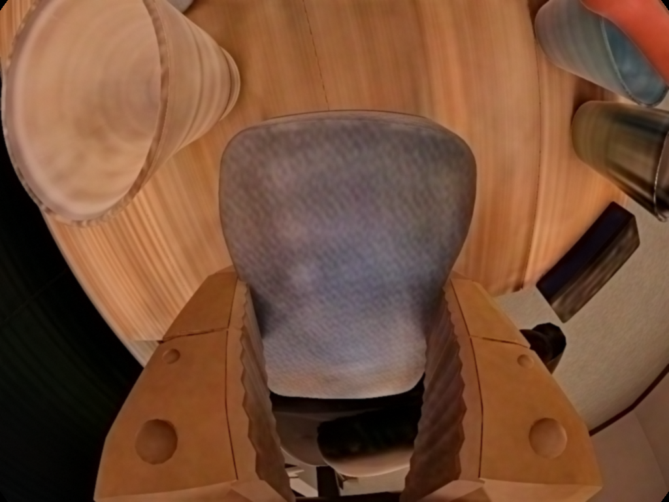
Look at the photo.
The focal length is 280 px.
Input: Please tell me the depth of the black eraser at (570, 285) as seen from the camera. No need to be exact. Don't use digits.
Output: nineteen centimetres
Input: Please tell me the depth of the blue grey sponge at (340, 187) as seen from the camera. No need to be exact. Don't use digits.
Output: seven centimetres
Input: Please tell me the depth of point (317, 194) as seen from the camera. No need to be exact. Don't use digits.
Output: seven centimetres
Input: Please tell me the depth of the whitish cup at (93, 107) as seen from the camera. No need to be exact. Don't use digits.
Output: ten centimetres
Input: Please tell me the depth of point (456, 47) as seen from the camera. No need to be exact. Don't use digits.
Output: thirteen centimetres
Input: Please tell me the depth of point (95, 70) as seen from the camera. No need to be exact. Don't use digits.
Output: nine centimetres
